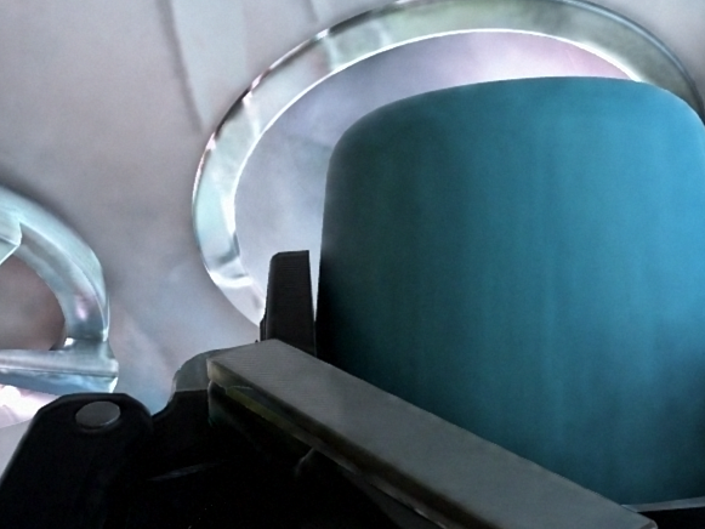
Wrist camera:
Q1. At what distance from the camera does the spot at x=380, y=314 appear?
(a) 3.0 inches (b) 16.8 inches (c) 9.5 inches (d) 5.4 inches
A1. (d)

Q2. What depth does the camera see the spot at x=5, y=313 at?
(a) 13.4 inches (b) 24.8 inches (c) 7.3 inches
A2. (a)

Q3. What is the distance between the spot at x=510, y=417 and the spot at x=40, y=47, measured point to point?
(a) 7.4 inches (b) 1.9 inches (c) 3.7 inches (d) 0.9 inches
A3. (a)

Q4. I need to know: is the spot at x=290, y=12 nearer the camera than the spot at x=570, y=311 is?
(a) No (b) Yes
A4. (a)

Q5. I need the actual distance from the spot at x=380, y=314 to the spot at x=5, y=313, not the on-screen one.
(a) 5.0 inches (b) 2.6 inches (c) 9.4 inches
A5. (c)

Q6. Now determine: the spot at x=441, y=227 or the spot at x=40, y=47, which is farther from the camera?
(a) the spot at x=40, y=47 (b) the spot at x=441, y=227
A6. (a)

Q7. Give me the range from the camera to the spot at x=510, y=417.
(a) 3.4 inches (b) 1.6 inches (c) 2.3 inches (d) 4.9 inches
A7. (d)

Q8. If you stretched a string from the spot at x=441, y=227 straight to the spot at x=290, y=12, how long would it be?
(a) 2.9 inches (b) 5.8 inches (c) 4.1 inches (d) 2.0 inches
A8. (b)

